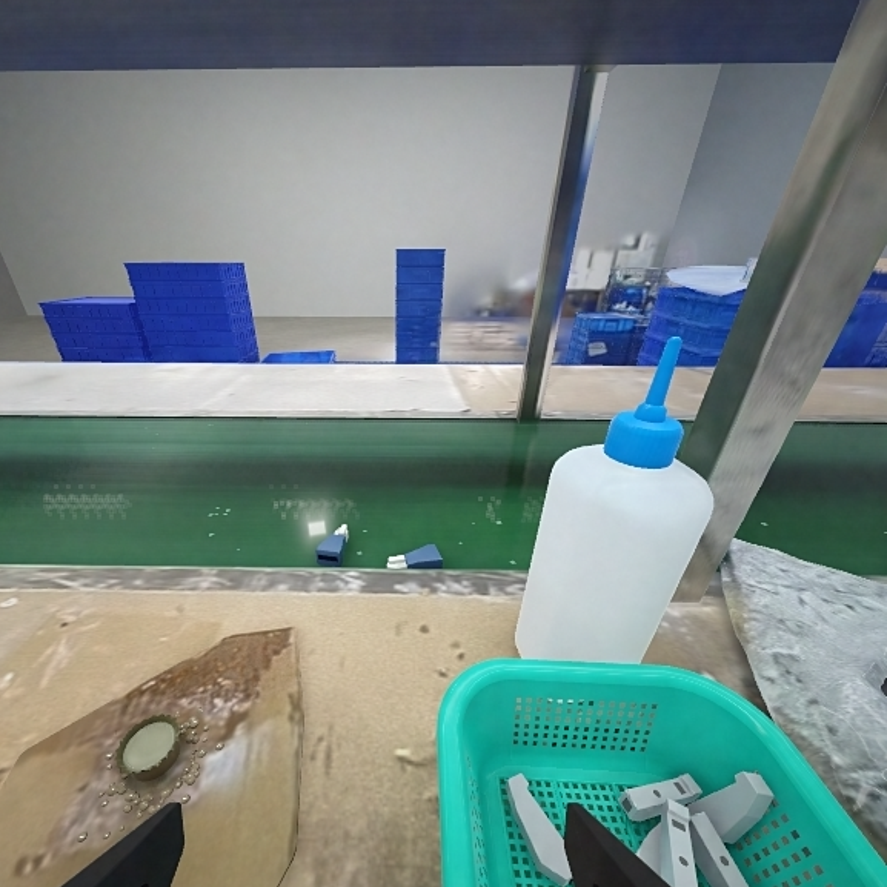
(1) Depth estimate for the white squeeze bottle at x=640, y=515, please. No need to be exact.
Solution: approximately 18 cm
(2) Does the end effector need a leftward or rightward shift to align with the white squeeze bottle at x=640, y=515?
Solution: right
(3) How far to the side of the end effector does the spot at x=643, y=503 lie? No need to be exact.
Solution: 11 cm to the right
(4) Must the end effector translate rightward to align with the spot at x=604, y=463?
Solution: yes
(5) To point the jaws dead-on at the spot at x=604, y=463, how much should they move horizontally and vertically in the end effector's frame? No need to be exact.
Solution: 11 cm to the right, 8 cm up
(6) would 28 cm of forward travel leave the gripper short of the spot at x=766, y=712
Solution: no
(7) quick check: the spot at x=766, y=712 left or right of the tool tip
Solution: right
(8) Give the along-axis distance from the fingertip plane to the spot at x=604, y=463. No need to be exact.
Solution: approximately 10 cm
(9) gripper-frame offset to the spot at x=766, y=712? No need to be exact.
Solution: 23 cm to the right, 7 cm down, 13 cm forward
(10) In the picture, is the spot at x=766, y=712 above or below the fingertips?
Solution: above
